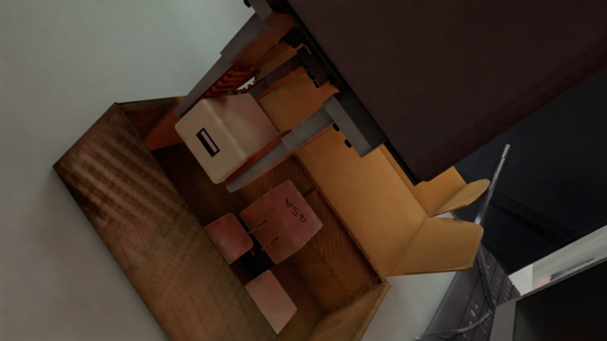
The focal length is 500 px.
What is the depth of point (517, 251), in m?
0.746
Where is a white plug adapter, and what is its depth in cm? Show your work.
Pixel: (242, 135)
Opposite edges: (203, 98), (247, 160)
Span in pixels = √((247 - 203)² + (160 - 98)²) = 76 px
Real span ≈ 3.4 cm
Depth = focal length · real span / span in pixels = 500 · 3.4 / 76 = 22.4 cm
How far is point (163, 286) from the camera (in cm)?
24.7
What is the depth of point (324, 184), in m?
0.357
